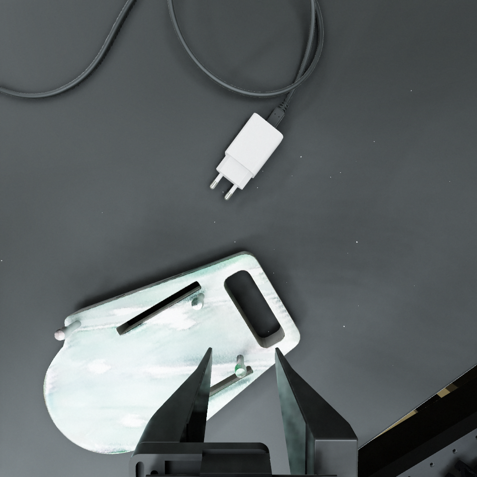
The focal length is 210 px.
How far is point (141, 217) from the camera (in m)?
0.237
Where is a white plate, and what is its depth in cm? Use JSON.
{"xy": [111, 356], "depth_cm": 22.6}
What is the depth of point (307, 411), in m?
0.113
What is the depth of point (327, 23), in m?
0.224
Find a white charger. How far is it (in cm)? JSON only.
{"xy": [250, 139], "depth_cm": 21.0}
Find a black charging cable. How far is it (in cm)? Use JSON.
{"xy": [291, 88], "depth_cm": 21.3}
